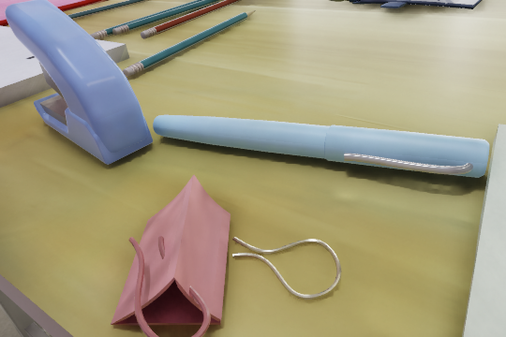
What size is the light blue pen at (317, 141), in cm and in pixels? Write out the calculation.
Real span ≈ 14.3 cm
Edge pixels: (152, 125), (488, 159)
Span in pixels = √((488 − 152)² + (159 − 125)²) = 338 px
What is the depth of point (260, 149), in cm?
17.5
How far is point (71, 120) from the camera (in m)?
0.187
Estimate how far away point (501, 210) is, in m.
0.125
